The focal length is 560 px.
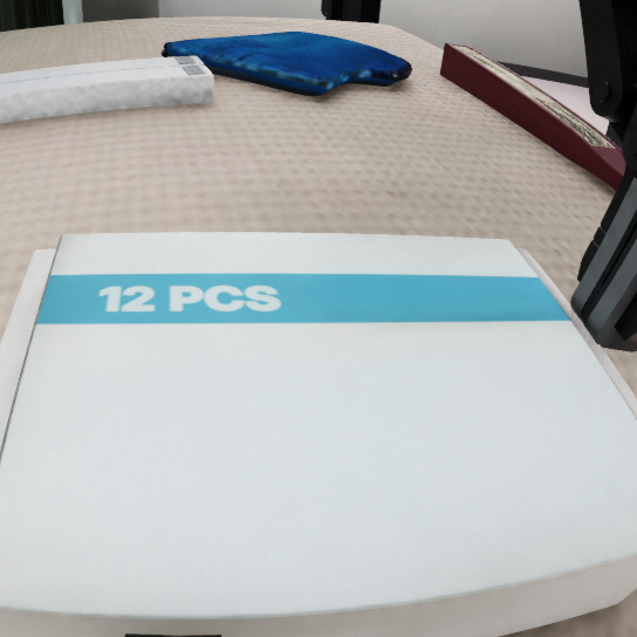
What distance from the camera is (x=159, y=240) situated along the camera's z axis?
0.132 m

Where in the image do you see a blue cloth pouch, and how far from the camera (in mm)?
(317, 57), 370 mm

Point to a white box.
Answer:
(388, 442)

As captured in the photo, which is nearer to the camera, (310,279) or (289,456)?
(289,456)

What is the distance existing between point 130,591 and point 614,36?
0.154m

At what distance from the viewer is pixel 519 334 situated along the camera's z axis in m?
0.122

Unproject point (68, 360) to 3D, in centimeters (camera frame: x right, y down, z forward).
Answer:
(-4.6, 0.8, 9.7)

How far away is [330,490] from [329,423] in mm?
14

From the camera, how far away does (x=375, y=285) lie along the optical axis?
129 millimetres

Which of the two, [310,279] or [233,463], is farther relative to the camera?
[310,279]

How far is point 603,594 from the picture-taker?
0.329ft

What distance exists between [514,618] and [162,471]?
74 millimetres

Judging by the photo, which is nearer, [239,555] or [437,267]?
[239,555]

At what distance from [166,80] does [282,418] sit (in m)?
0.283

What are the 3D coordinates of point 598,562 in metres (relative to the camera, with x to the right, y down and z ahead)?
(0.048, 0.038, 0.079)

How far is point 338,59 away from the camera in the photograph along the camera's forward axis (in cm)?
38.3

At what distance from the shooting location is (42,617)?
0.219 ft

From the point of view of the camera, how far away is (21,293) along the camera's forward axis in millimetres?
112

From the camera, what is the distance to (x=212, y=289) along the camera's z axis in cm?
12.0
